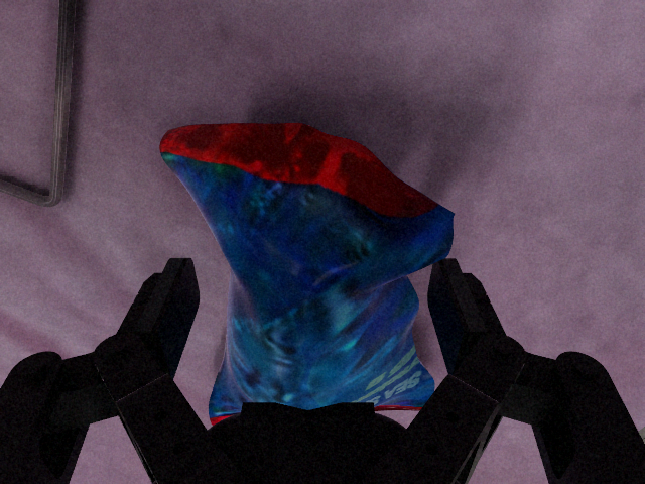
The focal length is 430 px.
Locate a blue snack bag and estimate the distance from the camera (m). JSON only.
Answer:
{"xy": [288, 201], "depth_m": 0.116}

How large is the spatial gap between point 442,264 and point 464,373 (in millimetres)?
46

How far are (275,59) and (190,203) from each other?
6.8 centimetres

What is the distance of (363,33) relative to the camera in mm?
143

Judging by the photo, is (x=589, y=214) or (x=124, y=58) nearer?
(x=124, y=58)

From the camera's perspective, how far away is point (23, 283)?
0.205 m

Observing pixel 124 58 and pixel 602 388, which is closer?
pixel 602 388

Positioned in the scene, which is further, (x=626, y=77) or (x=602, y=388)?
(x=626, y=77)

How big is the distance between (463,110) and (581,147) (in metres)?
0.050

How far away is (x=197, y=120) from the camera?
0.523ft

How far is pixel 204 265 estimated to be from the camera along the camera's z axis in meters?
0.198

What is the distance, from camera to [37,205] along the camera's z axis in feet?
0.573

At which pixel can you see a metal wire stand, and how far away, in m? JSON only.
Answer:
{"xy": [6, 187], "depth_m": 0.170}

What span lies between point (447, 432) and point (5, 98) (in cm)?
18.0

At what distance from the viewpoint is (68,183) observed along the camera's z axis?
174 mm

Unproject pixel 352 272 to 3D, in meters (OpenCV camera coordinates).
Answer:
(0.008, 0.008, 0.116)

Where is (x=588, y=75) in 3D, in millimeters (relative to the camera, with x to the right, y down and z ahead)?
(93, -58, 150)

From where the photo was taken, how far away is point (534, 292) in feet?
0.679

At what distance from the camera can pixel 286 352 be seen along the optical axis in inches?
5.46
